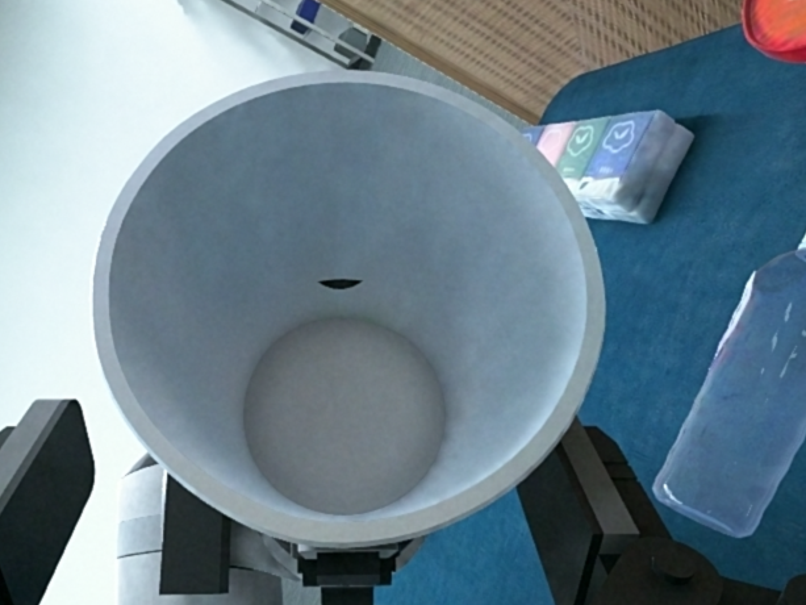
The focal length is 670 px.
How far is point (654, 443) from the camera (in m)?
0.472
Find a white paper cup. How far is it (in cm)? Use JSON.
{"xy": [283, 162], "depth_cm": 12.1}
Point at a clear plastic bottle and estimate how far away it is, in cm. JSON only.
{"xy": [759, 442], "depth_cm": 35.5}
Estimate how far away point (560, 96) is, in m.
0.766
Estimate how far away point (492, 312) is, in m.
0.132
